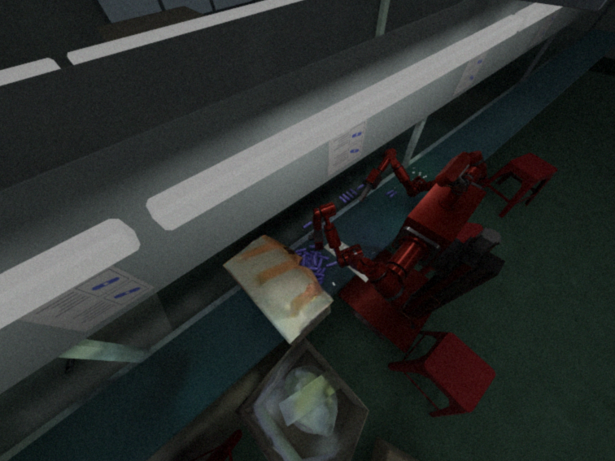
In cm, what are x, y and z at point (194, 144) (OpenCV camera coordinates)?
(-26.5, -20.3, 52.0)

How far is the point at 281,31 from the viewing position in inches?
38.11

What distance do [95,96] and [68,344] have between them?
2.588 feet

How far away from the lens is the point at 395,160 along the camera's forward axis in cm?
127.2

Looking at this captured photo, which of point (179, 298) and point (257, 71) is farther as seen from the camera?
point (179, 298)

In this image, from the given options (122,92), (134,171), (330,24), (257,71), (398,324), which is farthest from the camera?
(398,324)

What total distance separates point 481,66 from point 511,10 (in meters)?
0.232

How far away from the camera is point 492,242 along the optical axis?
30.16 inches

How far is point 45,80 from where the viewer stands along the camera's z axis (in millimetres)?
654

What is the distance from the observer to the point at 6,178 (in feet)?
2.389

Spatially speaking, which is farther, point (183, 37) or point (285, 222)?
point (285, 222)

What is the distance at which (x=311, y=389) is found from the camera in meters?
1.235

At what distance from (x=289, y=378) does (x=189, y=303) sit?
2.529 ft

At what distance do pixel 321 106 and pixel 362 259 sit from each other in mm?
557

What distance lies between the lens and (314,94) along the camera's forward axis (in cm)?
64.8

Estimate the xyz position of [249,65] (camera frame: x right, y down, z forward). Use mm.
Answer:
(-256, -730, 974)

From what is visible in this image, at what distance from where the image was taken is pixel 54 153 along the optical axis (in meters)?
0.761
